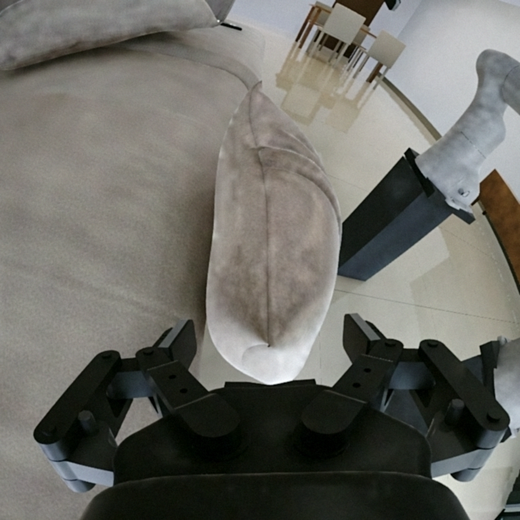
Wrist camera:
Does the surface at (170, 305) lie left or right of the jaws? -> left
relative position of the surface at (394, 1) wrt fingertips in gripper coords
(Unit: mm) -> right: 167 mm, up: 364 mm and forward: 103 mm
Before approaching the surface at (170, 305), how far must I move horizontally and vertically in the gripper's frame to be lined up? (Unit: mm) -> left: 84 mm and down: 11 mm
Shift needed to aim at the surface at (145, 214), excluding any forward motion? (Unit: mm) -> left: 117 mm and up: 69 mm
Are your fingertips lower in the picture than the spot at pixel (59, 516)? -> no
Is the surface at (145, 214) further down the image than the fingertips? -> no
